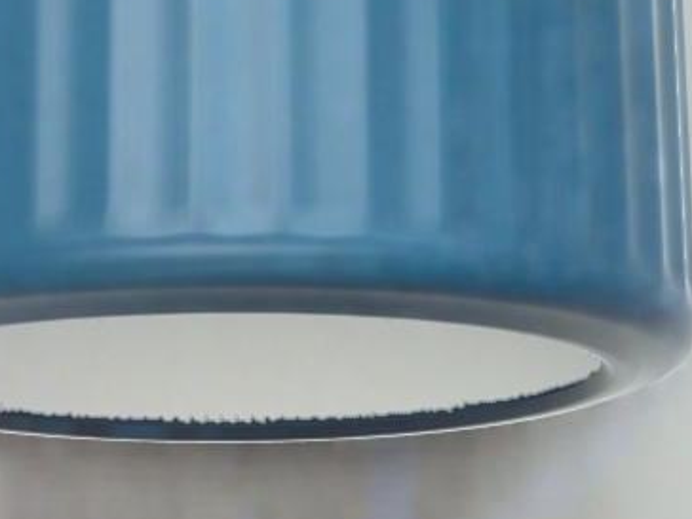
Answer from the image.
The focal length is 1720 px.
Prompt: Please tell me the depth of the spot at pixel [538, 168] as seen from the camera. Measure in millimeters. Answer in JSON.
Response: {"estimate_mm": 115}

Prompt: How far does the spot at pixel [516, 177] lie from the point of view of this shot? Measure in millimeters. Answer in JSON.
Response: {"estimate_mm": 114}

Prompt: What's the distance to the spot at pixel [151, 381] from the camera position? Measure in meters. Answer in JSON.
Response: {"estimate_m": 0.144}

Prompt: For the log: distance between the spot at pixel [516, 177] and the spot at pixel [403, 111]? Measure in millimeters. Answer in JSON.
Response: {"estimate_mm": 9}

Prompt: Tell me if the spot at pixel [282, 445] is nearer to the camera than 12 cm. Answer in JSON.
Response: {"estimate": false}

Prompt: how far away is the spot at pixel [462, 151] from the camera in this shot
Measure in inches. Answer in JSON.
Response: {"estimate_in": 4.4}

